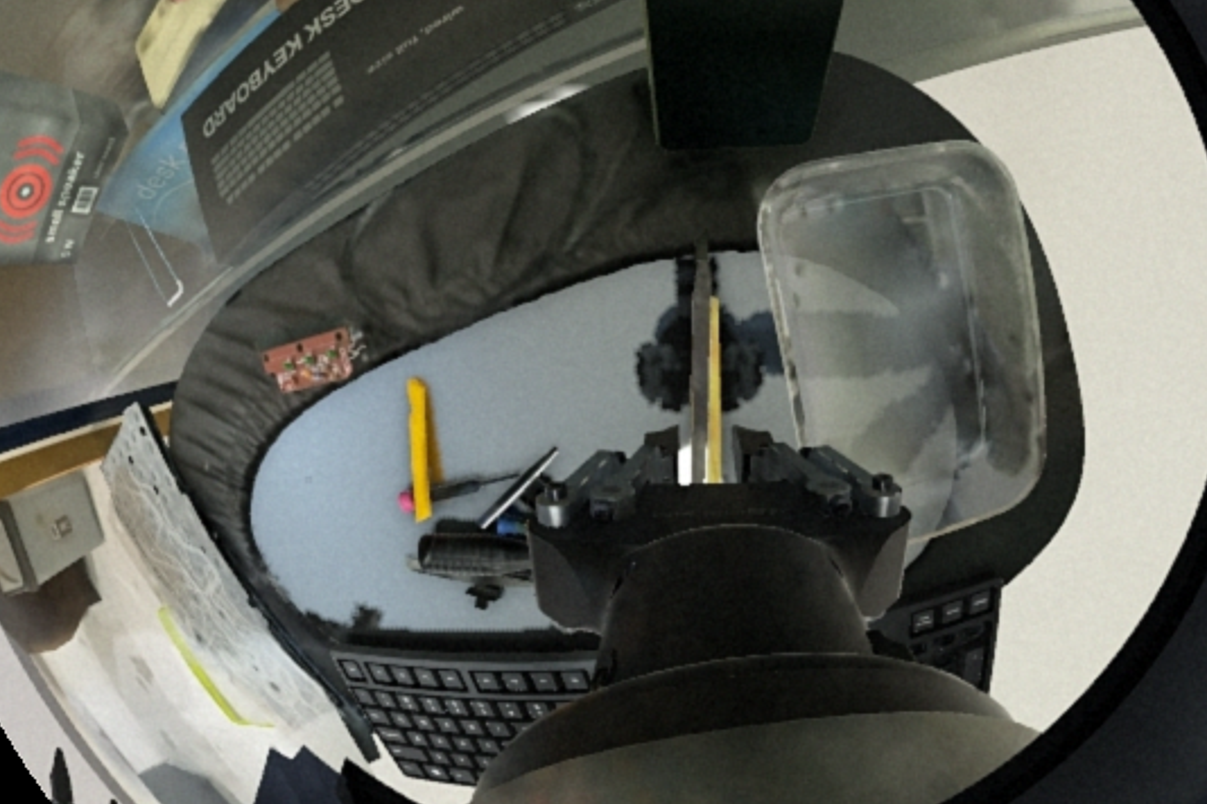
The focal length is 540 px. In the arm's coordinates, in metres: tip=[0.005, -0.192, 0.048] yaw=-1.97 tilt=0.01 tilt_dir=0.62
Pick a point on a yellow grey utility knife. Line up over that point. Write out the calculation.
Yellow grey utility knife: pixel (708, 342)
Going straight down, the gripper lands at: (703, 420)
Offset right in the image: about 0.003 m
Offset up in the image: about 0.037 m
Image right, in the arm's axes = (cos(yaw), sin(yaw)) = (cos(-1.97), sin(-1.97)) = (-0.389, -0.921)
Image up, in the arm's axes = (-sin(yaw), cos(yaw)) = (0.921, -0.389)
Move = offset right * image right + offset up * image up = 0.003 * (-0.389, -0.921) + 0.037 * (0.921, -0.389) = (0.033, -0.017) m
Goal = tip + move = (0.005, -0.192) + (0.033, -0.017) = (0.038, -0.209) m
Length of the move = sqrt(0.033^2 + (-0.017)^2) = 0.037 m
Lined up to begin with (within 0.02 m)? 0.037 >= 0.02, so no
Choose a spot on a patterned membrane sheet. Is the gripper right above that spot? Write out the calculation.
Patterned membrane sheet: pixel (220, 635)
Going straight down, the gripper lands at: (703, 420)
Offset right in the image: about -0.371 m
Offset up in the image: about -0.190 m
Image right, in the arm's axes = (cos(yaw), sin(yaw)) = (cos(-1.97), sin(-1.97)) = (-0.389, -0.921)
Image up, in the arm's axes = (-sin(yaw), cos(yaw)) = (0.921, -0.389)
Move = offset right * image right + offset up * image up = -0.371 * (-0.389, -0.921) + (-0.190) * (0.921, -0.389) = (-0.031, 0.416) m
Goal = tip + move = (0.005, -0.192) + (-0.031, 0.416) = (-0.026, 0.224) m
Length of the move = sqrt((-0.031)^2 + 0.416^2) = 0.417 m
Lined up (within 0.02 m)? 0.417 >= 0.02, so no
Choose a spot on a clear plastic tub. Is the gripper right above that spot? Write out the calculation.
Clear plastic tub: pixel (855, 254)
Going straight down, the gripper lands at: (703, 420)
Offset right in the image: about 0.072 m
Offset up in the image: about 0.077 m
Image right, in the arm's axes = (cos(yaw), sin(yaw)) = (cos(-1.97), sin(-1.97)) = (-0.389, -0.921)
Image up, in the arm's axes = (-sin(yaw), cos(yaw)) = (0.921, -0.389)
Move = offset right * image right + offset up * image up = 0.072 * (-0.389, -0.921) + 0.077 * (0.921, -0.389) = (0.043, -0.096) m
Goal = tip + move = (0.005, -0.192) + (0.043, -0.096) = (0.048, -0.288) m
Length of the move = sqrt(0.043^2 + (-0.096)^2) = 0.105 m
Lined up (within 0.02 m)? 0.105 >= 0.02, so no
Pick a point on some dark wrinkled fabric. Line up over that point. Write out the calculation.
Dark wrinkled fabric: pixel (469, 213)
Going straight down, the gripper lands at: (703, 420)
Offset right in the image: about -0.111 m
Offset up in the image: about 0.101 m
Image right, in the arm's axes = (cos(yaw), sin(yaw)) = (cos(-1.97), sin(-1.97)) = (-0.389, -0.921)
Image up, in the arm's axes = (-sin(yaw), cos(yaw)) = (0.921, -0.389)
Move = offset right * image right + offset up * image up = -0.111 * (-0.389, -0.921) + 0.101 * (0.921, -0.389) = (0.136, 0.063) m
Goal = tip + move = (0.005, -0.192) + (0.136, 0.063) = (0.141, -0.129) m
Length of the move = sqrt(0.136^2 + 0.063^2) = 0.150 m
Lined up to begin with (within 0.02 m)? 0.150 >= 0.02, so no
